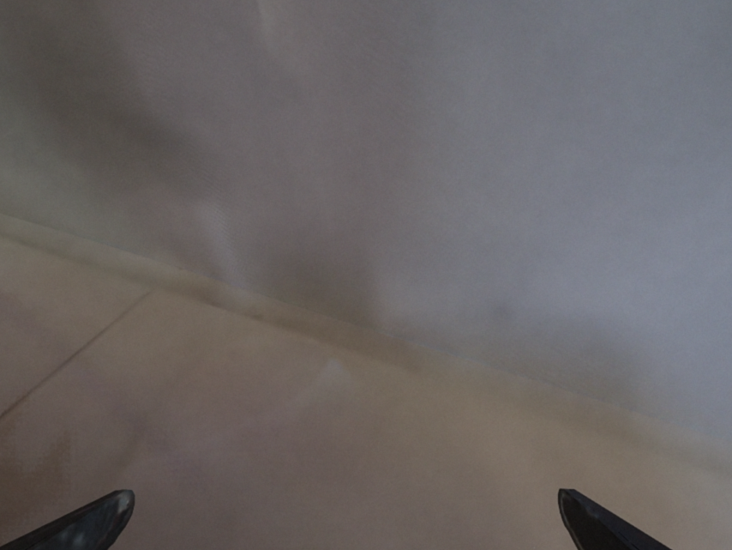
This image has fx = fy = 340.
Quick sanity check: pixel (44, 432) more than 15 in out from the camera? nope
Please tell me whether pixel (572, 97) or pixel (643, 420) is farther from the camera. pixel (643, 420)
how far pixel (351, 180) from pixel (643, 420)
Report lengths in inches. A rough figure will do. 9 in
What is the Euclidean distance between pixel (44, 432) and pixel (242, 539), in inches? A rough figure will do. 5 in
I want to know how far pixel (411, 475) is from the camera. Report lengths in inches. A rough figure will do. 7 in
